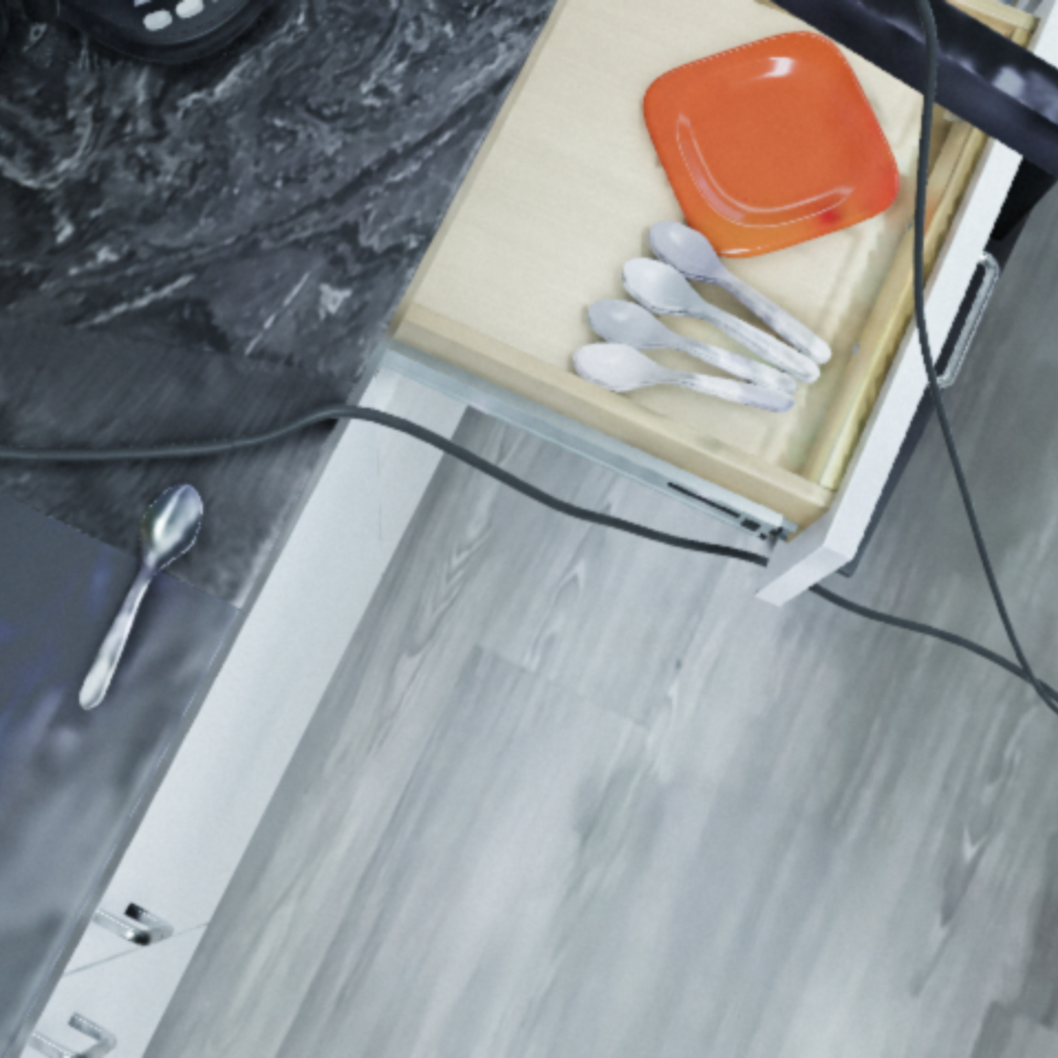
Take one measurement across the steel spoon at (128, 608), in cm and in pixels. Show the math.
Physical size ≈ 13.5 cm
Edge pixels: (81, 703), (191, 485)
Size in the image = √((191 - 81)² + (703 - 485)²) = 244 px
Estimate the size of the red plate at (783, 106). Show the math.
Physical size ≈ 15.7 cm
Edge pixels: (668, 178), (872, 110)
Size in the image = √((872 - 668)² + (178 - 110)²) = 215 px
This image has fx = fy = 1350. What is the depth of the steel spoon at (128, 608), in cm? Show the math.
Depth = focal length · physical size / size in the image = 1350 · 13.5 / 244 = 74.7 cm
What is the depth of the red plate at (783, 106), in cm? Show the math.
Depth = focal length · physical size / size in the image = 1350 · 15.7 / 215 = 98.6 cm
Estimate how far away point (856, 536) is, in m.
0.807
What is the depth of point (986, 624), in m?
1.606
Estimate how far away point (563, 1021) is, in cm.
151.1
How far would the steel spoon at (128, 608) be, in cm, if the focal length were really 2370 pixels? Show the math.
Depth = focal length · physical size / size in the image = 2370 · 13.5 / 244 = 131.1 cm
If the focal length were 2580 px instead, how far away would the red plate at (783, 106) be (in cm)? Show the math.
Depth = focal length · physical size / size in the image = 2580 · 15.7 / 215 = 188.4 cm
